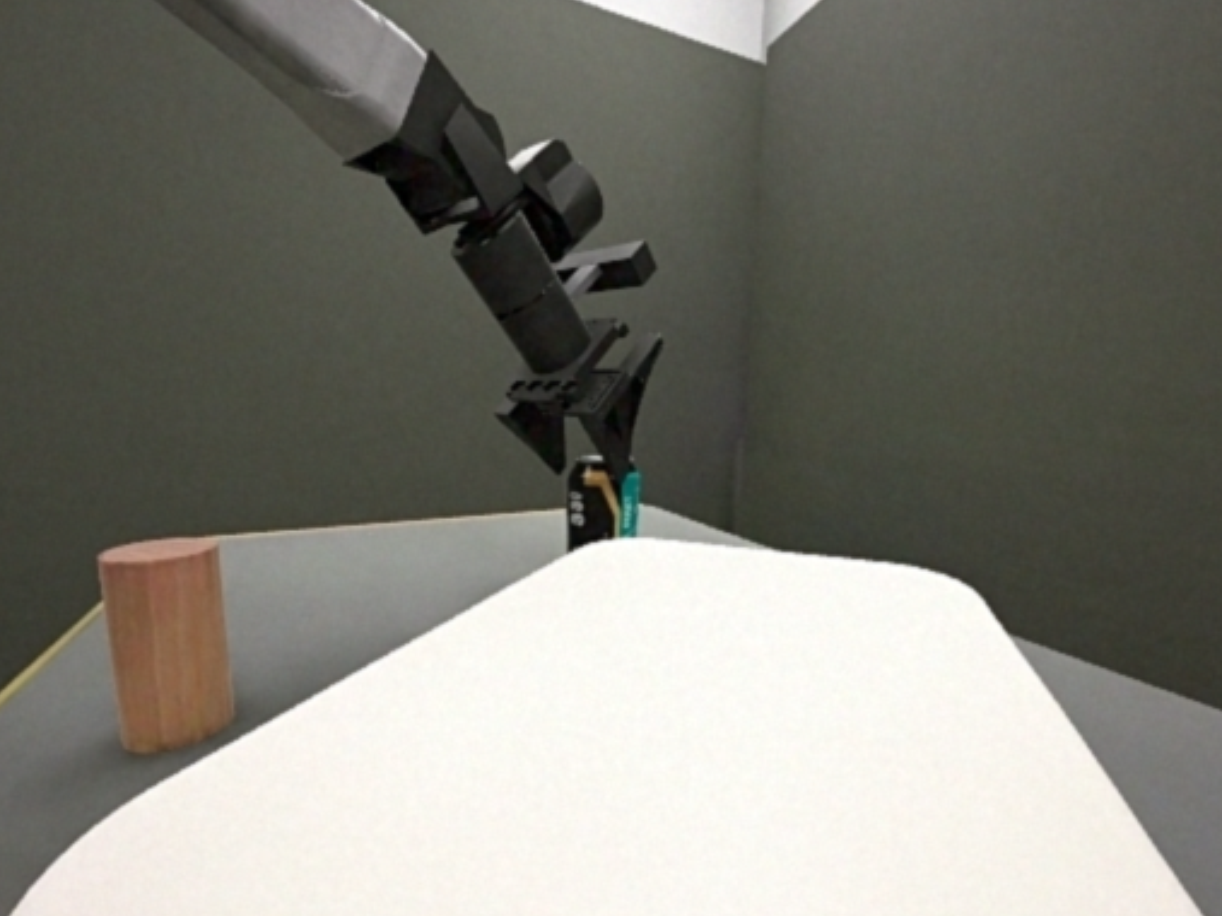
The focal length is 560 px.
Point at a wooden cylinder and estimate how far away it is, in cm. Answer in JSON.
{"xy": [177, 601], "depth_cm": 25.9}
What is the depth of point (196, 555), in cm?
26.4
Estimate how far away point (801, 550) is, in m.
1.650
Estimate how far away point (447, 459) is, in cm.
155.9
